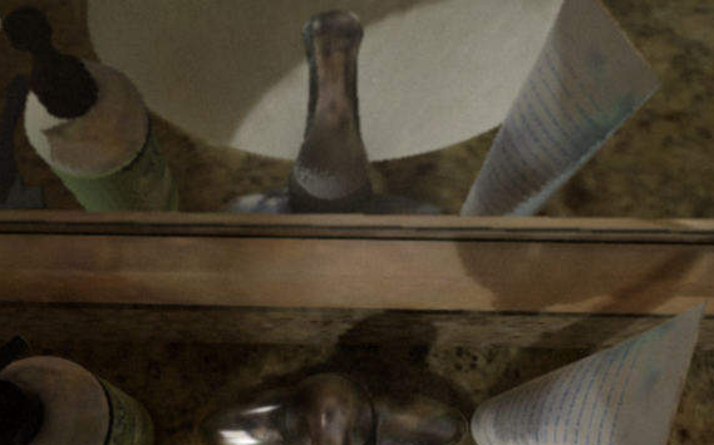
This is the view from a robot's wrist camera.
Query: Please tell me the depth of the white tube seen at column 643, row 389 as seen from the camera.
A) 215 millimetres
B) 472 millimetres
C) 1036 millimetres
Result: A
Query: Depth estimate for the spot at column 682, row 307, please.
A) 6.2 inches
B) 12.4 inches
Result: B
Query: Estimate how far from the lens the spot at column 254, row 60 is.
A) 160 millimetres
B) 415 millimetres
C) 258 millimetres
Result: A
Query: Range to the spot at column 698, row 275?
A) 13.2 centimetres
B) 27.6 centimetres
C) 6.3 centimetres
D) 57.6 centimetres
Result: B
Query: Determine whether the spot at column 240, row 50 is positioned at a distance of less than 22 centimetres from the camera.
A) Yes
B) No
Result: A
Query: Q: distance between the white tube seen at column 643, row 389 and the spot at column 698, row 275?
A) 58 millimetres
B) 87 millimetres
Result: B
